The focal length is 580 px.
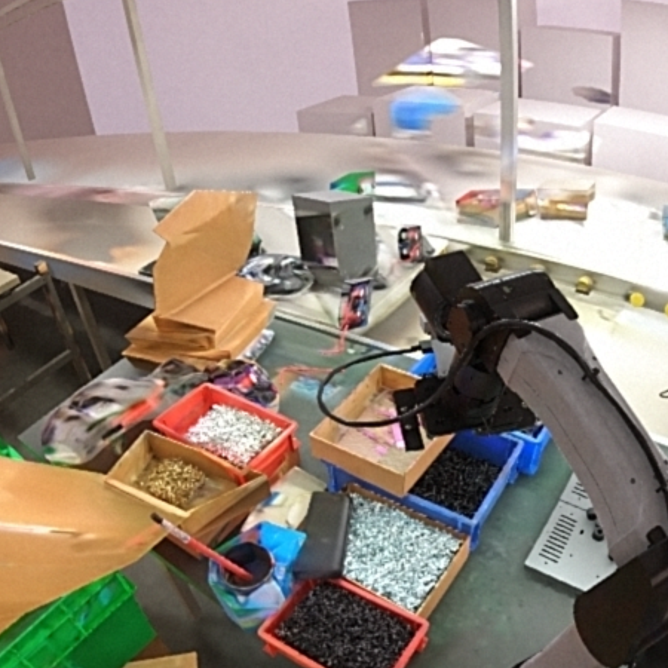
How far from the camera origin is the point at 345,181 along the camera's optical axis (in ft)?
6.79

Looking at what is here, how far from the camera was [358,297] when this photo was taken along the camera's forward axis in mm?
1400

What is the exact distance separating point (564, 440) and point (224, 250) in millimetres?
1086

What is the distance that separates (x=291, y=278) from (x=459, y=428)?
1094 mm

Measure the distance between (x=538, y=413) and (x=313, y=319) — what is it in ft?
3.54

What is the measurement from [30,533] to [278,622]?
16.66 inches

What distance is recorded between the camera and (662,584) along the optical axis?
0.951 feet

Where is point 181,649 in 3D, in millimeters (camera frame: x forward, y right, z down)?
(1478, -440, 907)

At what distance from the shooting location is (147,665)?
2.583ft

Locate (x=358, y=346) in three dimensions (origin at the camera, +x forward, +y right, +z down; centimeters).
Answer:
(134.9, 5.6, 2.9)

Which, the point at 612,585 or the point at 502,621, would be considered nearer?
the point at 612,585

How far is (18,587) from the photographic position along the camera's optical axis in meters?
0.72

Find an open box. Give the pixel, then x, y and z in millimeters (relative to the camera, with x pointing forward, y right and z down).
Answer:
(205, 241), at (1296, -288, -214)

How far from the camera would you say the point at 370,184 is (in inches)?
86.78

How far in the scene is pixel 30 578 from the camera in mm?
729

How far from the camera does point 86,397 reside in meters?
1.15

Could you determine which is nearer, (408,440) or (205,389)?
(408,440)

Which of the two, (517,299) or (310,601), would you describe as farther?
(310,601)
